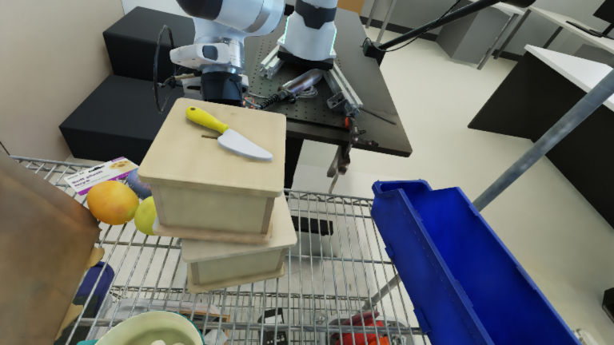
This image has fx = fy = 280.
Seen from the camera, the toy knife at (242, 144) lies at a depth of 332mm.
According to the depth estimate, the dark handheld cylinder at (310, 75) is 803mm from the camera.
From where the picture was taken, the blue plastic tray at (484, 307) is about 457mm away.
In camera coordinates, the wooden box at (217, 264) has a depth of 389mm.
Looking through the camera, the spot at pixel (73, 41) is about 1307mm away.
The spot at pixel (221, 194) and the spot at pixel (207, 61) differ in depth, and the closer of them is the spot at pixel (221, 194).
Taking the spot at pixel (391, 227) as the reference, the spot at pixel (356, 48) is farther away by 661mm.
